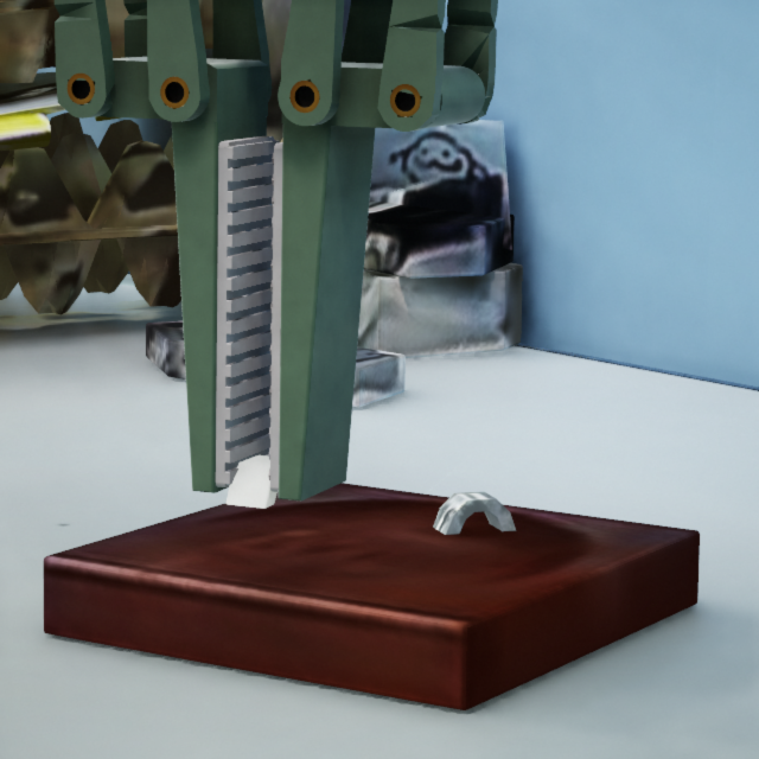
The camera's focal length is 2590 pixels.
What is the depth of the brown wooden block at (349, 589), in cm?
53.8
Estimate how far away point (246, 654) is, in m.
0.51
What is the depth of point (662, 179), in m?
0.90
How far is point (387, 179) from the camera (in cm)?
100.4
